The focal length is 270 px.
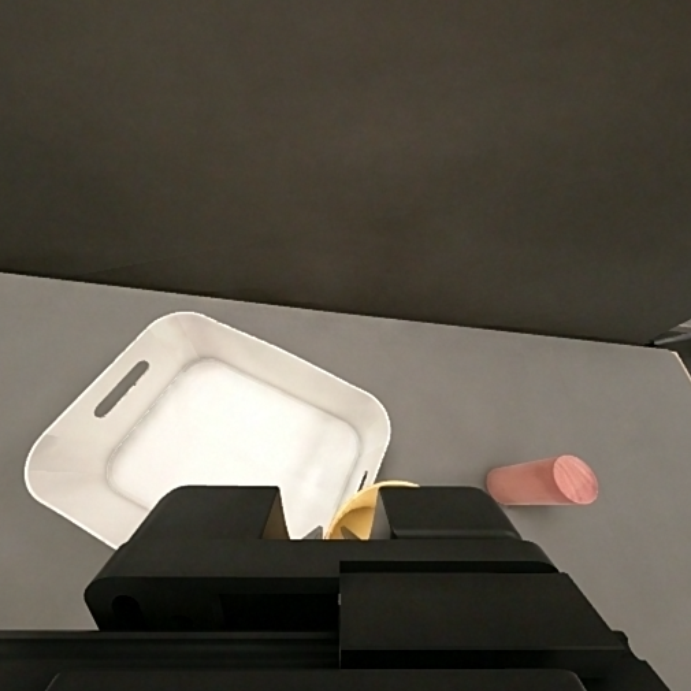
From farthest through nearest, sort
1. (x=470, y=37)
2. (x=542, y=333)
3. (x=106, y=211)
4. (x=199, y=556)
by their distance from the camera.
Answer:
(x=542, y=333), (x=106, y=211), (x=470, y=37), (x=199, y=556)

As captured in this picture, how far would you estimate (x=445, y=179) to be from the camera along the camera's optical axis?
12.97 inches

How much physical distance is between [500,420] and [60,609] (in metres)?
0.53

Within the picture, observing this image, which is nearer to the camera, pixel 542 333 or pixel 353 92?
pixel 353 92

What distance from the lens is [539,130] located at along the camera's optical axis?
29.6 centimetres

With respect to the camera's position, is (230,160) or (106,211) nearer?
(230,160)

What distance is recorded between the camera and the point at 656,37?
252 millimetres

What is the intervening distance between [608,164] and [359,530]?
422mm

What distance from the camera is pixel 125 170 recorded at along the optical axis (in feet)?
1.05

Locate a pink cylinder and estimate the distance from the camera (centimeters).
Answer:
(582,483), 24.9 centimeters

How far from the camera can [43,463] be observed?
214 mm

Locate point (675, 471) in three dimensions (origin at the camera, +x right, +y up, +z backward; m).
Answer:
(0.469, -0.193, -0.387)

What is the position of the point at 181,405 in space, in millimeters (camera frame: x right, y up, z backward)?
(-210, -86, -328)

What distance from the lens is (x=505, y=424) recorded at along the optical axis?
386 millimetres

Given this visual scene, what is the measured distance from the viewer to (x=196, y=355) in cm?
35.8

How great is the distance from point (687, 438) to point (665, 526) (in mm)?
159

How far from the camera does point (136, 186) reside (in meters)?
0.34

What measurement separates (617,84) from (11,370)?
68.7 centimetres
